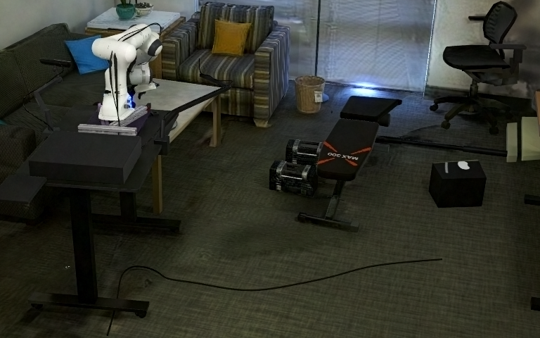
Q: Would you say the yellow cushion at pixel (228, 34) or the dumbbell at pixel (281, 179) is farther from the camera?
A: The yellow cushion lies farther out.
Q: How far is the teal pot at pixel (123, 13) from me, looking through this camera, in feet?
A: Somewhere near 20.6 feet.
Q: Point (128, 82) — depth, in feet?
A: I'd estimate 15.7 feet.
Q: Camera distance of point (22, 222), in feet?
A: About 15.8 feet.
